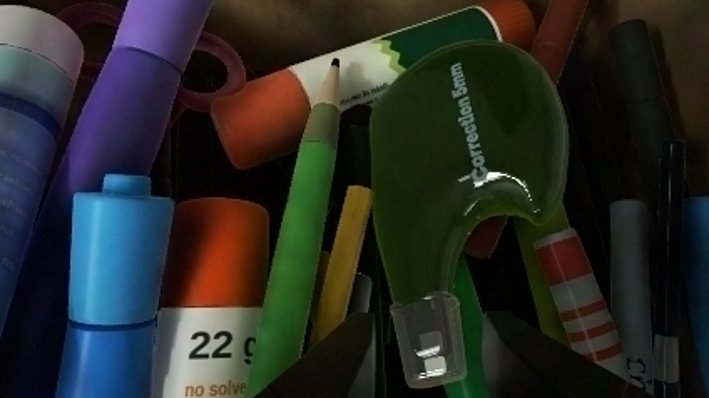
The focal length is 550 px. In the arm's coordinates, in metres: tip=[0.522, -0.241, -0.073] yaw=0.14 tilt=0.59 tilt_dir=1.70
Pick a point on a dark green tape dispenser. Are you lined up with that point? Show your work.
Dark green tape dispenser: at (479, 132)
Spot straight below the gripper: (423, 344)
Error right in the image ~ 0.013 m
Error up in the image ~ 0.046 m
Image right, in the arm's axes = (cos(yaw), sin(yaw)) = (cos(0.14), sin(0.14)) = (0.990, 0.140)
Image up, in the arm's axes = (-sin(yaw), cos(yaw)) = (-0.140, 0.990)
Move = error right * image right + error up * image up = 0.013 * (0.990, 0.140) + 0.046 * (-0.140, 0.990) = (0.006, 0.047) m
New position = tip + move = (0.522, -0.241) + (0.006, 0.047) = (0.528, -0.194) m
Length of the move = sqrt(0.006**2 + 0.047**2) = 0.047 m
Lined up (within 0.02 m)? 0.047 >= 0.02, so no
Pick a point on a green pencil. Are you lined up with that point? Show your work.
Green pencil: at (313, 173)
Spot straight below the gripper: (423, 344)
Error right in the image ~ -0.025 m
Error up in the image ~ 0.038 m
Image right, in the arm's axes = (cos(yaw), sin(yaw)) = (cos(0.14), sin(0.14)) = (0.990, 0.140)
Image up, in the arm's axes = (-sin(yaw), cos(yaw)) = (-0.140, 0.990)
Move = error right * image right + error up * image up = -0.025 * (0.990, 0.140) + 0.038 * (-0.140, 0.990) = (-0.030, 0.034) m
New position = tip + move = (0.522, -0.241) + (-0.030, 0.034) = (0.492, -0.207) m
Length of the move = sqrt((-0.030)**2 + 0.034**2) = 0.045 m
Lined up (within 0.02 m)? 0.045 >= 0.02, so no
